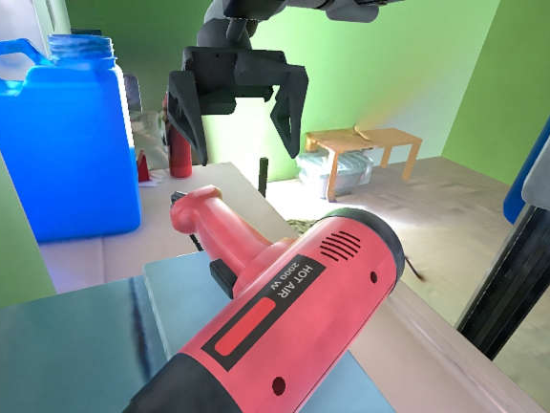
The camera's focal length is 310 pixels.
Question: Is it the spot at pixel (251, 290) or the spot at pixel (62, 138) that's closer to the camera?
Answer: the spot at pixel (251, 290)

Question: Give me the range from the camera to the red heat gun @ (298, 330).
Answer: about 14.7 cm

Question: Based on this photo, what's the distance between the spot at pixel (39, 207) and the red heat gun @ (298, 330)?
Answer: about 69.9 cm

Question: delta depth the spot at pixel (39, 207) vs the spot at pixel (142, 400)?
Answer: about 50.6 cm

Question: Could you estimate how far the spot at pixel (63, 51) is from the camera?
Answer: about 53.3 cm

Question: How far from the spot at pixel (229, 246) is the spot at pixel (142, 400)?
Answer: about 11.8 cm

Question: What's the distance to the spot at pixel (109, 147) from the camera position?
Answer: about 61.1 cm

